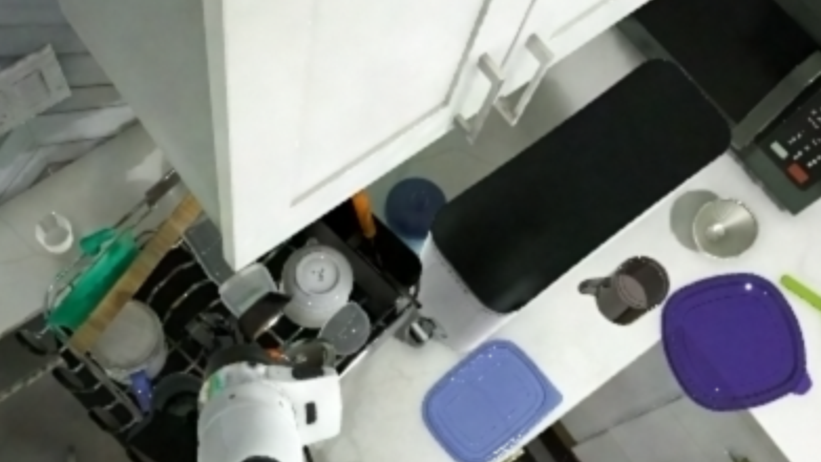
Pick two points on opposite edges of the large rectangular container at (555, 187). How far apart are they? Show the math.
Actual span ≈ 13.5 cm
Opposite edges: (543, 135), (618, 232)
Apparent span = √((618 − 543)² + (232 − 135)²) = 123 px
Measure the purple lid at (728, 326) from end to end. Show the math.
Actual span ≈ 17.7 cm
Opposite edges: (716, 275), (749, 408)
Apparent span = √((749 − 716)² + (408 − 275)²) = 137 px
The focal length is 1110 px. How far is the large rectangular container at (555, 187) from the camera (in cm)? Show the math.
Distance from the camera = focal length × actual span ÷ apparent span = 1110 × 13.5 ÷ 123 = 121.8 cm
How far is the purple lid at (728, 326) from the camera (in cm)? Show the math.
Distance from the camera = focal length × actual span ÷ apparent span = 1110 × 17.7 ÷ 137 = 143.4 cm
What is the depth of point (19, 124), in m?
1.279
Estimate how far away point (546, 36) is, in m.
1.032
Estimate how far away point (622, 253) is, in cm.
148.7
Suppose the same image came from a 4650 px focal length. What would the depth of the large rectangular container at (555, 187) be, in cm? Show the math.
Distance from the camera = focal length × actual span ÷ apparent span = 4650 × 13.5 ÷ 123 = 510.4 cm
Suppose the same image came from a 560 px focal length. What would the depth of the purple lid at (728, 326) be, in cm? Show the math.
Distance from the camera = focal length × actual span ÷ apparent span = 560 × 17.7 ÷ 137 = 72.4 cm
